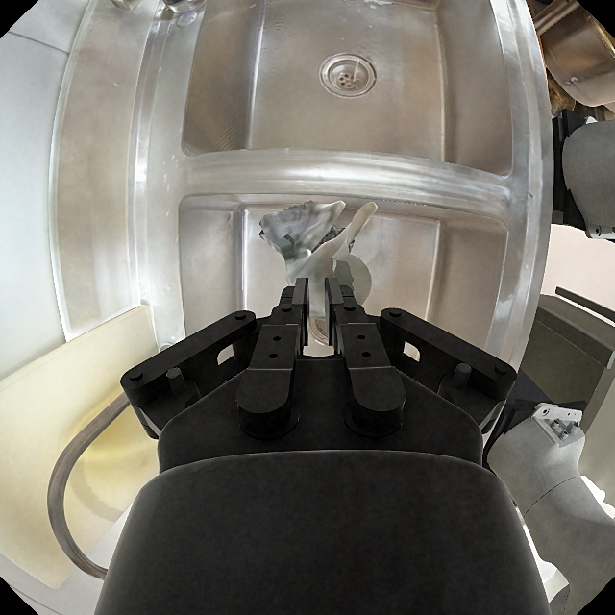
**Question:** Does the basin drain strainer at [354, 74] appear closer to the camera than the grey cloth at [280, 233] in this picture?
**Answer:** Nope.

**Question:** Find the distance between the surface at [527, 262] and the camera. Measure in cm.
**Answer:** The camera is 27.8 cm from the surface at [527, 262].

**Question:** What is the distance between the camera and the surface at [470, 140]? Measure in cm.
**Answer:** The surface at [470, 140] sits about 34.6 cm away.

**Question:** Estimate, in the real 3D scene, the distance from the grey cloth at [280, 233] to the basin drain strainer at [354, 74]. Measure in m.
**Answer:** Close to 0.505 m.

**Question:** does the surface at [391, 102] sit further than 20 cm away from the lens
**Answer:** Yep.

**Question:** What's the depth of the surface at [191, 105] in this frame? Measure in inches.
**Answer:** I'd estimate 10.8 in.

